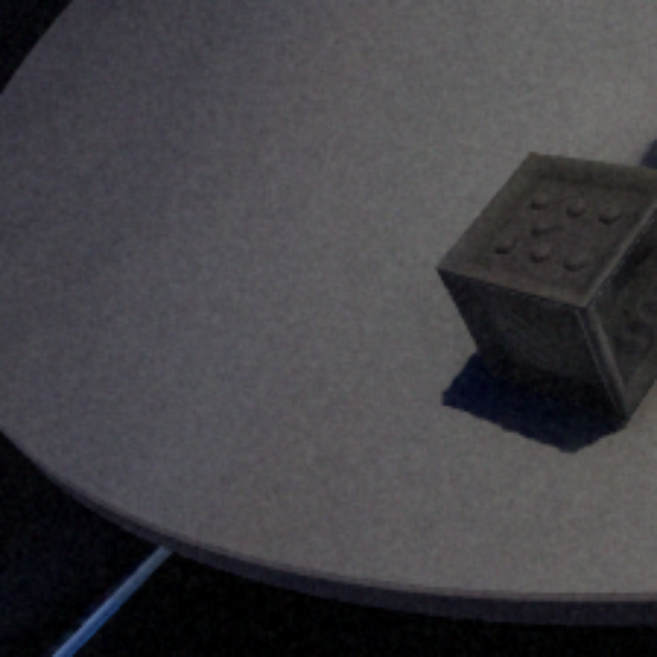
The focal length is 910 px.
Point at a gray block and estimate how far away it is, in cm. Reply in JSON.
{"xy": [576, 258], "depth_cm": 25.8}
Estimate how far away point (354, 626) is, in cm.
114.1
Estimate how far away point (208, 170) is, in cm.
49.8
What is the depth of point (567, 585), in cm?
25.2
